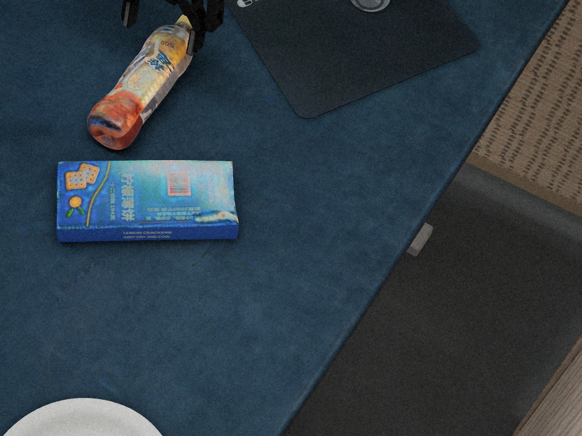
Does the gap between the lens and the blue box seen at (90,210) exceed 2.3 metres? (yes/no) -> No
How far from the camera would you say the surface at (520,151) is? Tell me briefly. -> Approximately 2.19 metres.
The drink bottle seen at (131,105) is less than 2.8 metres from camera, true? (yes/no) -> Yes
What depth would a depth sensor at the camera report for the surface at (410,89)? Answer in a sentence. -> That's 1.48 metres.
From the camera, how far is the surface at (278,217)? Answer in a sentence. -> I'd estimate 1.35 metres.
